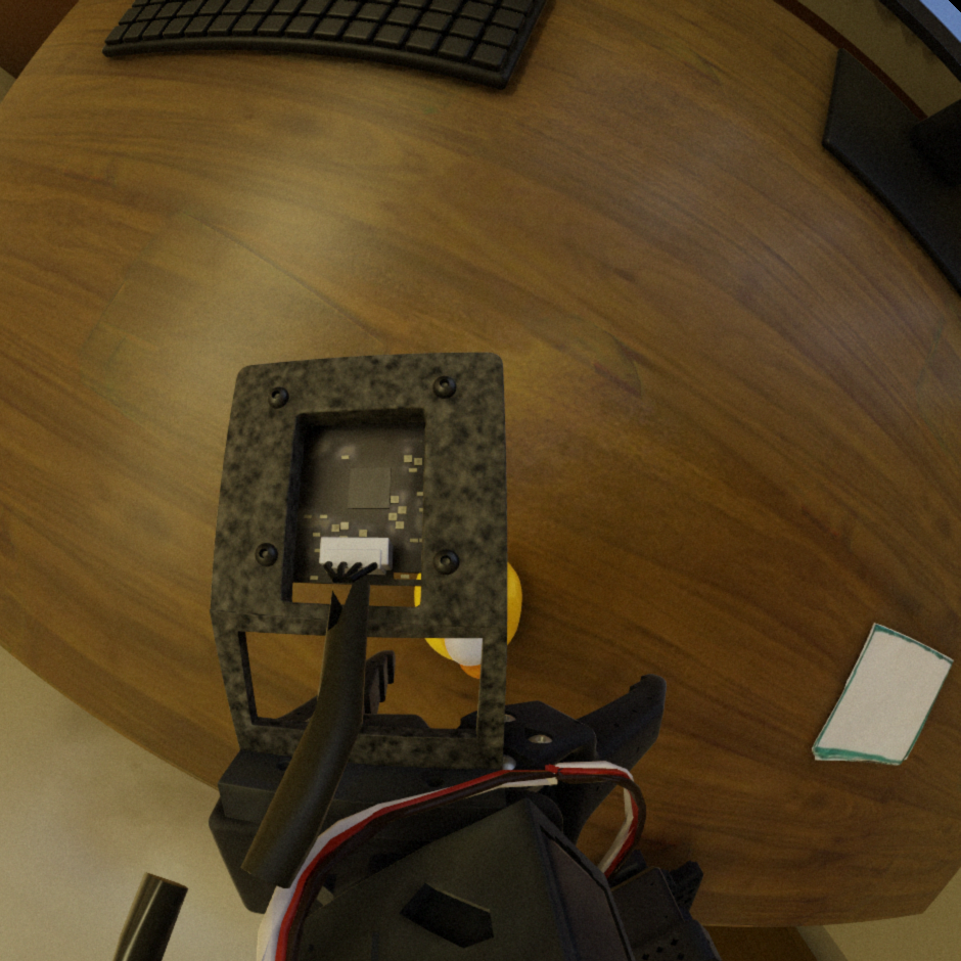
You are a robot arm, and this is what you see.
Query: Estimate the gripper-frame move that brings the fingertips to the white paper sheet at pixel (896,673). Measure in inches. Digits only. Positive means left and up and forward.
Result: [-13.6, -3.3, 2.5]
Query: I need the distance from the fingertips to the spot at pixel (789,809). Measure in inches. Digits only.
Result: 13.2
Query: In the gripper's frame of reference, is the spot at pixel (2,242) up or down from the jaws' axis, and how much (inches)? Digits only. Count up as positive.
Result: 8.8
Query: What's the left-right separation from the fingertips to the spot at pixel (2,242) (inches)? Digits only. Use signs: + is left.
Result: 11.6
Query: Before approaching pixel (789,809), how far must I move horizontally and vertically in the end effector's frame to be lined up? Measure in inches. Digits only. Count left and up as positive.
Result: [-10.6, -7.5]
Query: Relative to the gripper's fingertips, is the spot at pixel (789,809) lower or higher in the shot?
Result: lower
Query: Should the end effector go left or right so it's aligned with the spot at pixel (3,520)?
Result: left
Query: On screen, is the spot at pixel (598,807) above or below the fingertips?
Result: below
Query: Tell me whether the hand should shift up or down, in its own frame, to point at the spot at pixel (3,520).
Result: up
